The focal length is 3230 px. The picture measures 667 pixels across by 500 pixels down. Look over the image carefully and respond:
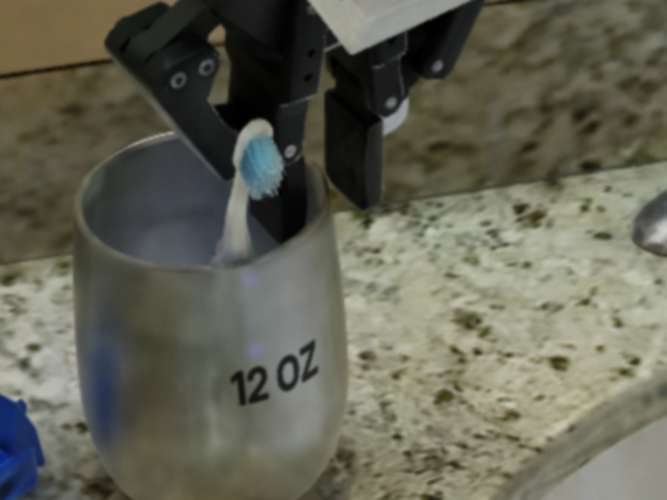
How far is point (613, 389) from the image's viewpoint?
1.091m

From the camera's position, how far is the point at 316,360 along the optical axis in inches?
39.50

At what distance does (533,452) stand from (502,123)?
6.22 inches

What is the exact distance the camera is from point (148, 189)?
103.8cm

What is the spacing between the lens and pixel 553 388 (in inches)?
43.03

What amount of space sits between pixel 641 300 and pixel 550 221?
0.058m

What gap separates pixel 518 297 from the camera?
44.73 inches

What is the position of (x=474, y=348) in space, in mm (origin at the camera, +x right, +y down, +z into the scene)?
(49, 34, 1113)

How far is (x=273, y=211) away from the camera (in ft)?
3.294

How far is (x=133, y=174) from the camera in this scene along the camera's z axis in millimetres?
1031

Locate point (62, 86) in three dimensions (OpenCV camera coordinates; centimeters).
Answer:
(-9.5, -5.7, 112.6)

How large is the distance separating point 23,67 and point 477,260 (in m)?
0.176

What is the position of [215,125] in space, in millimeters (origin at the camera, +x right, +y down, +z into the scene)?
(-34, -37, 947)

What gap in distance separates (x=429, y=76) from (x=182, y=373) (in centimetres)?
11.9

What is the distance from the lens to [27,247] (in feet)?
3.808

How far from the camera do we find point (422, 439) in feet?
3.520
